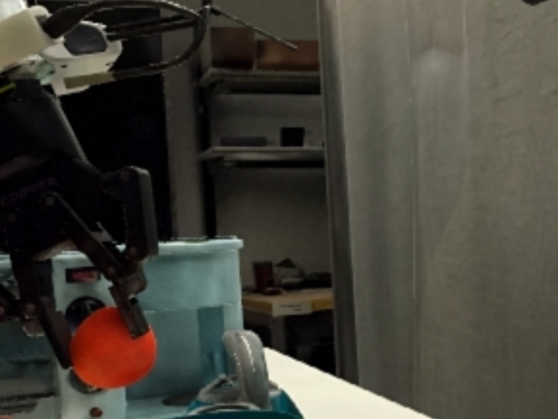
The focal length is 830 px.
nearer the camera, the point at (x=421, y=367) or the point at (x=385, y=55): point at (x=421, y=367)
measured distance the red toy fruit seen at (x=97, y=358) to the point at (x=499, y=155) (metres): 1.12
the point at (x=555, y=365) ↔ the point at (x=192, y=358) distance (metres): 0.68
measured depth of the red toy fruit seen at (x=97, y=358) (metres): 0.53
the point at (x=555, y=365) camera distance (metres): 1.31
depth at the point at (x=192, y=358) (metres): 0.93
